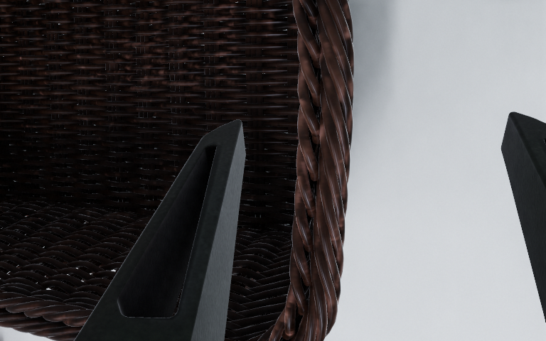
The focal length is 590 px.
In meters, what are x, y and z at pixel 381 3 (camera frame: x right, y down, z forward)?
(0.048, -0.074, 0.261)

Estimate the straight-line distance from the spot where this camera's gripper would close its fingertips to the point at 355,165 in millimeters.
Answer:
155

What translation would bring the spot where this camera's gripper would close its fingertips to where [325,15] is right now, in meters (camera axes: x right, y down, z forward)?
(-0.006, -0.038, 0.043)

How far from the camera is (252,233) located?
0.285m

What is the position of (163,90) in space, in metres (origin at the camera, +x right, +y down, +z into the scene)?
(-0.056, -0.041, 0.304)

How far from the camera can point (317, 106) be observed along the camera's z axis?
0.585 ft

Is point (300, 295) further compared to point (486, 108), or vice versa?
point (486, 108)

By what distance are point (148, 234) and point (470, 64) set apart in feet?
0.638

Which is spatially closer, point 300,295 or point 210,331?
point 210,331

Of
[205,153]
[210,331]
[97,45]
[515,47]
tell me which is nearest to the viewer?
[210,331]

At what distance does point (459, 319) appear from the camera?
0.266 metres

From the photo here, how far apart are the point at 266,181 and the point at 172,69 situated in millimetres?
75

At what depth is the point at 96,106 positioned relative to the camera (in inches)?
12.72

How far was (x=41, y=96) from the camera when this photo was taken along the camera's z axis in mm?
340

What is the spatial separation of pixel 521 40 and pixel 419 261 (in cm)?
10.5

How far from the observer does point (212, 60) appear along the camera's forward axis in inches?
11.38

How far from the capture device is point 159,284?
3.80 inches

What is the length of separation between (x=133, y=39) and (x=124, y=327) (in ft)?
0.832

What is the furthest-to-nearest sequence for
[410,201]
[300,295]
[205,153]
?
[410,201], [300,295], [205,153]

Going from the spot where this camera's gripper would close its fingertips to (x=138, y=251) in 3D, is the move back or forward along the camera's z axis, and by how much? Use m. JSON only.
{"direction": "back", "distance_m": 0.034}

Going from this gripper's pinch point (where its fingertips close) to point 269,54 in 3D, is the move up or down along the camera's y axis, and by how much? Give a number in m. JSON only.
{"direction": "up", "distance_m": 0.049}

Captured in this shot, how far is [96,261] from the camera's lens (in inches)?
10.83

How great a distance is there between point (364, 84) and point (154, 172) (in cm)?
11.9

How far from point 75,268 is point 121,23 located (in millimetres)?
130

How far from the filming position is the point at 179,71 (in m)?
0.295

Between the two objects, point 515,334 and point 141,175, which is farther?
point 141,175

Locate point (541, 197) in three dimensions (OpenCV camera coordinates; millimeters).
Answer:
(46, 5, 100)
